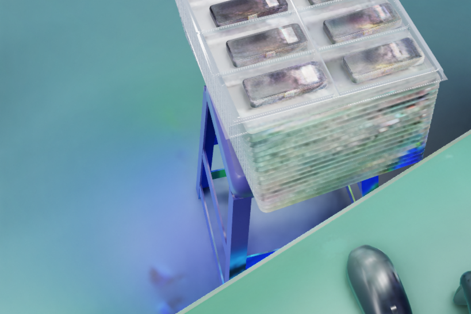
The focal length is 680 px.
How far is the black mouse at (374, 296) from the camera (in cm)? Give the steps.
Physical size ≈ 5.6 cm
Edges: (357, 304), (402, 284)
Size in the image = sqrt((402 - 357)^2 + (304 - 284)^2) = 49 px
Depth = focal length * physical size / size in the image = 680 * 5.6 / 49 = 77.7 cm
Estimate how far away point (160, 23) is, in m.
2.046
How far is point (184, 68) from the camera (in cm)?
194.3
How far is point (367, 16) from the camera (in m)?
1.029
